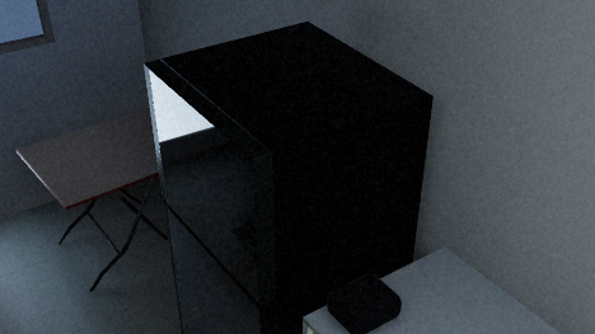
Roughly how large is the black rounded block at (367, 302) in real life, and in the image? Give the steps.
True size ≈ 18.9 cm
Edge pixels: (335, 319), (392, 290)
Size in the image = √((392 − 335)² + (319 − 290)²) = 64 px
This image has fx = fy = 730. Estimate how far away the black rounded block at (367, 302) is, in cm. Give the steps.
Distance from the camera = focal length × true size / size in the image = 730 × 18.9 / 64 = 215.6 cm
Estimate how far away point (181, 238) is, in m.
2.556
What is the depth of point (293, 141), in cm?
193.7
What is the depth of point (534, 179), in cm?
207.9
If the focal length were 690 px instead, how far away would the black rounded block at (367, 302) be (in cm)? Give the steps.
Distance from the camera = focal length × true size / size in the image = 690 × 18.9 / 64 = 203.8 cm
